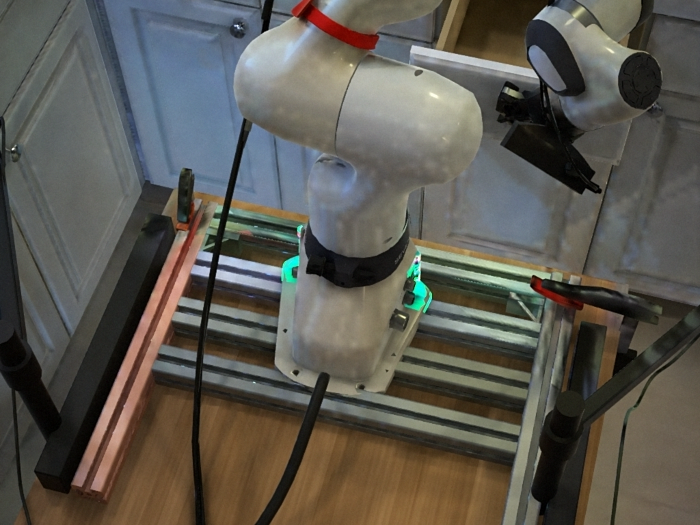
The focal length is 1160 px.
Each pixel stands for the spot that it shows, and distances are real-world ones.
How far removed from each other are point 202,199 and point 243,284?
0.584 feet

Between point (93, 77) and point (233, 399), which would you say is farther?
point (93, 77)

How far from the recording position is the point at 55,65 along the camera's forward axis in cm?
201.1

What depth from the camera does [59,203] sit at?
2150 mm

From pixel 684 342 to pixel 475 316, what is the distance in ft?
0.910

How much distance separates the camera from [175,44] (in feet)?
7.025

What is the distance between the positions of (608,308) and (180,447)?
0.538 metres

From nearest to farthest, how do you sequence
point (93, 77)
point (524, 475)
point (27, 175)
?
point (524, 475)
point (27, 175)
point (93, 77)

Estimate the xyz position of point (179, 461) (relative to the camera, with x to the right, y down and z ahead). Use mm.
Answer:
(-199, 232, 1347)

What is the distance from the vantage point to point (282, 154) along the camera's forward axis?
2.326 metres

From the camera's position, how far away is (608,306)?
1.394 m

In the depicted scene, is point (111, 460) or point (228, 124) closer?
point (111, 460)

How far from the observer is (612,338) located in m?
1.432

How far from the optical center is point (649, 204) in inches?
84.16

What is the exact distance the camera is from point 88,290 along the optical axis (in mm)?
2372

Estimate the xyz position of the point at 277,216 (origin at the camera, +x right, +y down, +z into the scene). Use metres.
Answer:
(-0.096, -0.062, 1.543)

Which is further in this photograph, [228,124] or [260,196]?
[260,196]

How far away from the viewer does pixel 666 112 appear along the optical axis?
1.927 meters

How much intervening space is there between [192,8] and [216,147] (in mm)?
386

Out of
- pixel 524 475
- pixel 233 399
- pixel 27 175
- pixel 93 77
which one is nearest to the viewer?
pixel 524 475

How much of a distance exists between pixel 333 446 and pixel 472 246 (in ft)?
3.647

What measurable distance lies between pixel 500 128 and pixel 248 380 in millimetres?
655

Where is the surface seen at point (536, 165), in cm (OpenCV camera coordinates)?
(25.3, -13.1, 156.8)
